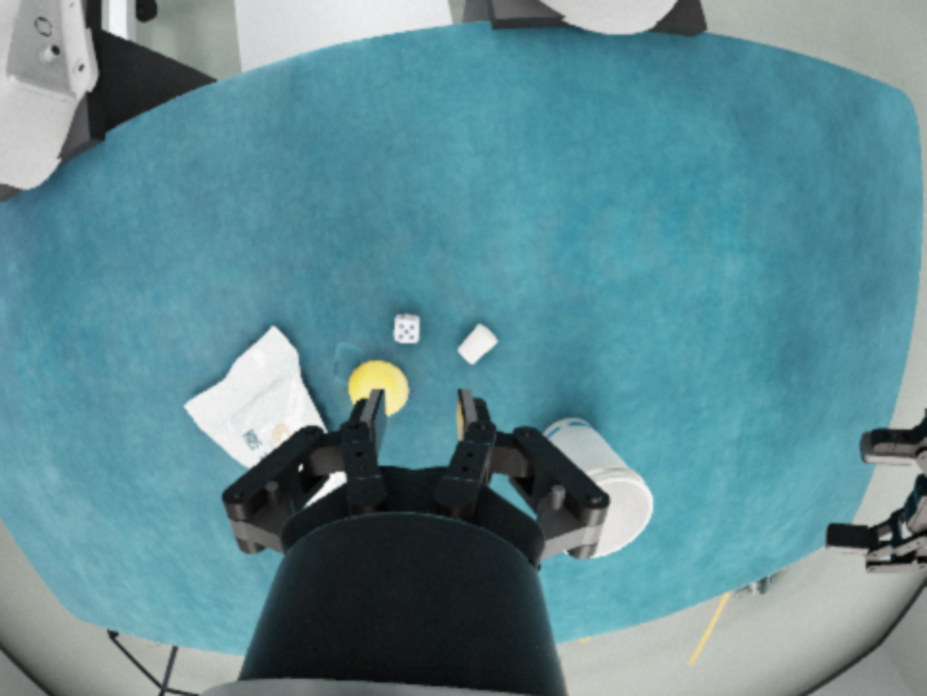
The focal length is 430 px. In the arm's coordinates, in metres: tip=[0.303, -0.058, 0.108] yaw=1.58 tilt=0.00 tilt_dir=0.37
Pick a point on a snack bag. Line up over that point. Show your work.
Snack bag: pixel (246, 401)
Where the gripper would land: (425, 341)
Offset right in the picture ~ -0.150 m
Offset up in the picture ~ -0.049 m
Picture right, in the arm's axes = (cos(yaw), sin(yaw)) = (cos(1.58), sin(1.58)) = (-0.009, 1.000)
Picture up, in the arm's axes = (-sin(yaw), cos(yaw)) = (-1.000, -0.009)
Move = offset right * picture right + offset up * picture up = -0.150 * (-0.009, 1.000) + (-0.049) * (-1.000, -0.009) = (0.050, -0.150) m
Target = tip + move = (0.303, -0.058) + (0.050, -0.150) = (0.353, -0.208) m
Distance to move = sqrt(0.050**2 + (-0.150)**2) = 0.158 m
Lined up already (within 0.02 m)? 0.158 >= 0.02, so no
